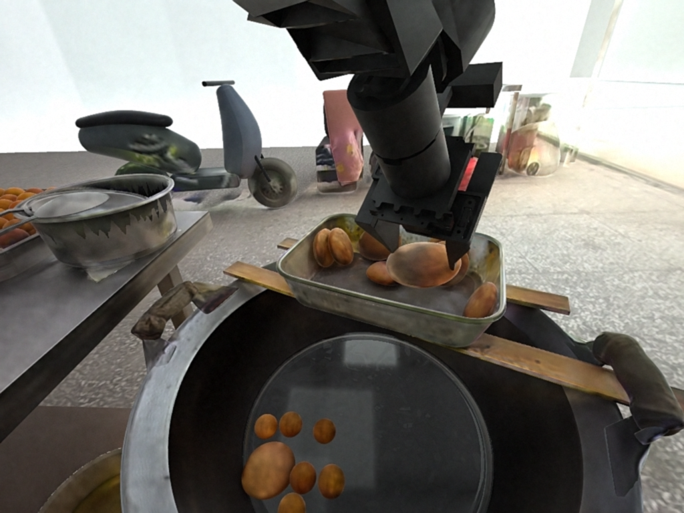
[request] Find the distance between the metal pot at (152, 232) and point (385, 87).
1: 29 centimetres
2: 44 centimetres
[reply] 2
[request] Estimate the camera's range to point (385, 87).
1: 19 centimetres
2: 9 centimetres
[reply] 1
[request] what's the gap in depth from point (28, 382) to point (362, 258)
1: 34 centimetres
2: 122 centimetres
3: 64 centimetres
[reply] 1
[request] Estimate the true distance between the fried ball at (269, 427) and point (132, 468).
1: 101 centimetres
2: 60 centimetres
3: 36 centimetres
4: 21 centimetres
[reply] 4
[request] Between point (132, 468) and the metal pot at (152, 232), which is further from where the shot was taken?
1: the metal pot at (152, 232)
2: point (132, 468)
[reply] 1
[request] Figure out whether the fried ball at (269, 427) or point (437, 60) is nearer the camera.
1: the fried ball at (269, 427)
2: point (437, 60)
[reply] 2
